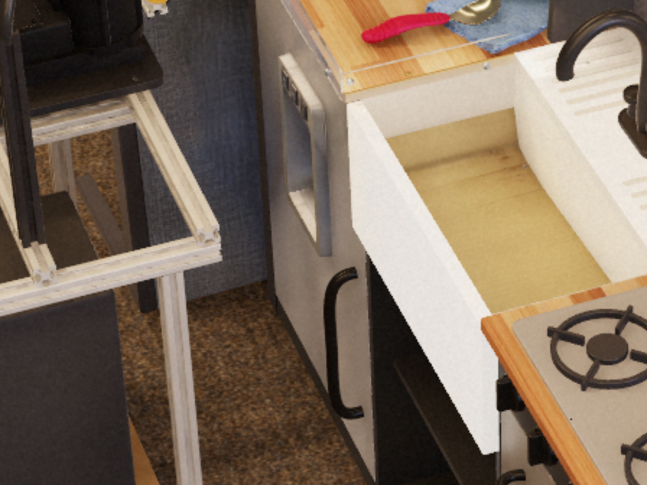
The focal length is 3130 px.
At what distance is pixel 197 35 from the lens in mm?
3230

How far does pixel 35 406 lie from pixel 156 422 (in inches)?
18.98

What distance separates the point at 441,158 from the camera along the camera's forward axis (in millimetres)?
2877

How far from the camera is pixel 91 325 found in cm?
275.5

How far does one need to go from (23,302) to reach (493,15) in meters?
0.528

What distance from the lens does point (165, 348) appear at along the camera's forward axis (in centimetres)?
275.0

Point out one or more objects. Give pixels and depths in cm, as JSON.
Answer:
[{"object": "spoon", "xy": [474, 15], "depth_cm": 287.7}]

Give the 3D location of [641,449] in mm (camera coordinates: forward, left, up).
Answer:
(2409, -245, -160)

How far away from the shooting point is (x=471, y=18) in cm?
287.4

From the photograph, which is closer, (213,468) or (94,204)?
(213,468)

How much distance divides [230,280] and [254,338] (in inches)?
3.53

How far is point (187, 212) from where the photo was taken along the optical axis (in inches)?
105.80

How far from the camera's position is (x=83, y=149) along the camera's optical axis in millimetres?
3632

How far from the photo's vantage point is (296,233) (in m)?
3.201

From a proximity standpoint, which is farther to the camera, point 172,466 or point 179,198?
point 172,466

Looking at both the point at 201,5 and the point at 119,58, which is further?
the point at 201,5

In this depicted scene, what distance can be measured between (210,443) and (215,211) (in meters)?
0.273

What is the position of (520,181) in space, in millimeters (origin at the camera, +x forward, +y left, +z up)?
(2864, -180, 56)
